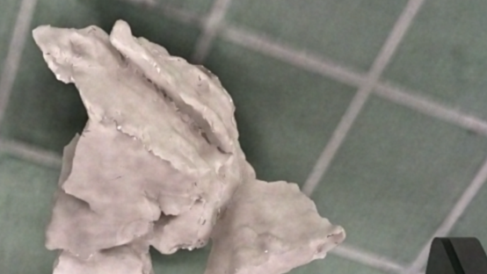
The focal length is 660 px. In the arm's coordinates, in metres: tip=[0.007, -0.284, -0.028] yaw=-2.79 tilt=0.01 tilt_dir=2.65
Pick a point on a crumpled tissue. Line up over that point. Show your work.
Crumpled tissue: pixel (135, 95)
Where the gripper would land: (199, 234)
Gap right in the picture ≈ -0.012 m
Gap up in the picture ≈ 0.027 m
Picture right, in the arm's axes = (cos(yaw), sin(yaw)) = (cos(-2.79), sin(-2.79)) = (-0.939, -0.344)
Picture up, in the arm's axes = (-sin(yaw), cos(yaw)) = (0.344, -0.939)
Move = gap right × picture right + gap up × picture up = -0.012 × (-0.939, -0.344) + 0.027 × (0.344, -0.939) = (0.021, -0.021) m
Goal = tip + move = (0.007, -0.284) + (0.021, -0.021) = (0.028, -0.305) m
Distance to move = √(0.021² + (-0.021)²) = 0.030 m
Lined up before the move (within 0.02 m)? 0.030 ≥ 0.02, so no
